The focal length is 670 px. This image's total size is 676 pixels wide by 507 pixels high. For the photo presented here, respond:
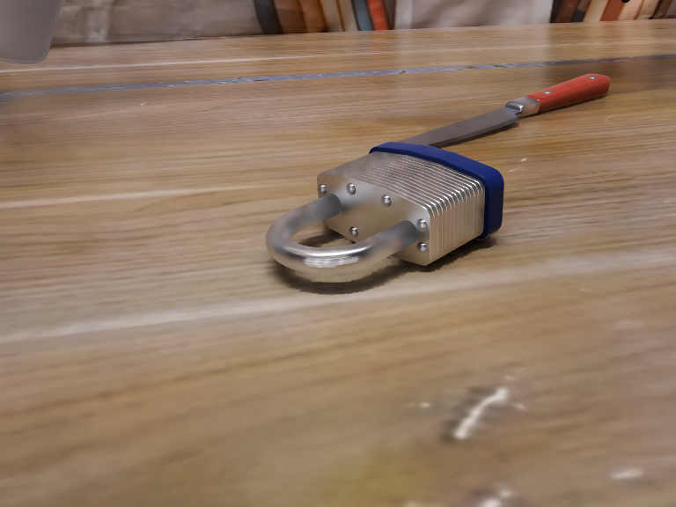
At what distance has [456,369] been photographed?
0.535ft

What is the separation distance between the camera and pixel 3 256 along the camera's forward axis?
22.6 cm

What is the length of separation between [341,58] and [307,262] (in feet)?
1.45

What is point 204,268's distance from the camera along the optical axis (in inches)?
8.49

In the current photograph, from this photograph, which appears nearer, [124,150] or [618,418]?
[618,418]

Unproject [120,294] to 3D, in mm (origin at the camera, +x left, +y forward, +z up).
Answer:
(65, 200, -12)

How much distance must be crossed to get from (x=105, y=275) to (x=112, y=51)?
0.51 m

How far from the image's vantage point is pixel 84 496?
0.13 meters

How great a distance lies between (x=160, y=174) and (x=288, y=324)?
148 millimetres

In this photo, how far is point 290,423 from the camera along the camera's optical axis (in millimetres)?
145

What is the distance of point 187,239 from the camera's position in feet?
0.78

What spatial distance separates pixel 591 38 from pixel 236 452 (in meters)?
0.69

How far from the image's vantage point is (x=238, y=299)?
19.6cm

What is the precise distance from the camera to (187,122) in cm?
39.1

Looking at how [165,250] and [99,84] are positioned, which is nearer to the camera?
[165,250]

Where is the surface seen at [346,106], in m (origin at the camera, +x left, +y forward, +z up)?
(-0.005, 0.423, 0.093)

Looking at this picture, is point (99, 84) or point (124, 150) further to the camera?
point (99, 84)
